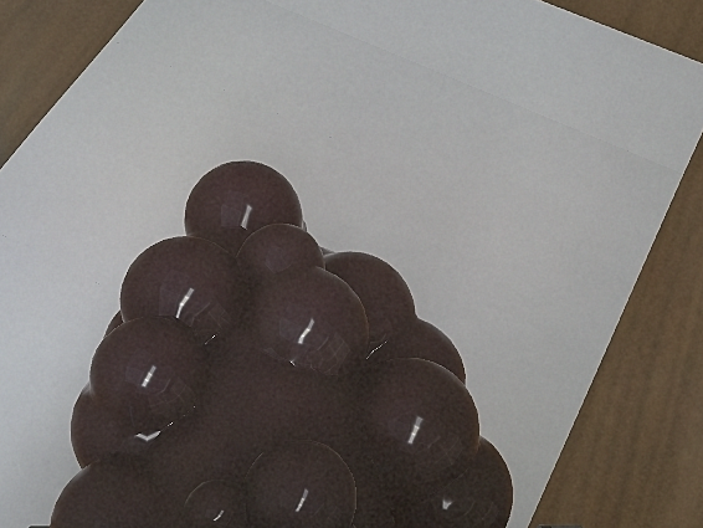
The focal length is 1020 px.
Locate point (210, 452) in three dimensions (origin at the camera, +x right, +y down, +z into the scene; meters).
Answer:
(-0.020, 0.027, 0.143)

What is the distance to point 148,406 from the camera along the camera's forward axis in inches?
5.72

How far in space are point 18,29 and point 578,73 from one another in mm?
219

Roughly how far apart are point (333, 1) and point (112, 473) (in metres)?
0.297

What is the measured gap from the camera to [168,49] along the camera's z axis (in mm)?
393

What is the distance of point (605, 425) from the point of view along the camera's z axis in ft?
1.071

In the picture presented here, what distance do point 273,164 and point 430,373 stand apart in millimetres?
219

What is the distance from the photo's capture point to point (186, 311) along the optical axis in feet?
0.512

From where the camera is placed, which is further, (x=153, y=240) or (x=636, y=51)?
(x=636, y=51)

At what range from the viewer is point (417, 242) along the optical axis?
353 millimetres

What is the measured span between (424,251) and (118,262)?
0.344ft

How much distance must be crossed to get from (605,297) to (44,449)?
0.190 meters

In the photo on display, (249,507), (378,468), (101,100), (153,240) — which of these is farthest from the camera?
(101,100)

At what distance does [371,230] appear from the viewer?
0.355 m

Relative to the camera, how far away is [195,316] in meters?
0.156

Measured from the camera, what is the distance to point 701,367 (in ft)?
1.110

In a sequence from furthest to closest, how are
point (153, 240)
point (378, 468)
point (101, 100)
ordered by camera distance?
point (101, 100)
point (153, 240)
point (378, 468)

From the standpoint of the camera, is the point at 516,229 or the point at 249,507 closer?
the point at 249,507

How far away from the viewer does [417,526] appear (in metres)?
0.160

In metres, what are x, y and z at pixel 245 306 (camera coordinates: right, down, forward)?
(-0.017, 0.007, 0.161)

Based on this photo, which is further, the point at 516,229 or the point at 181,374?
the point at 516,229

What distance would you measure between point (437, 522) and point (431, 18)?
0.916ft

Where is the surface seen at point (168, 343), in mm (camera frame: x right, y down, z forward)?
(-27, 12, 147)
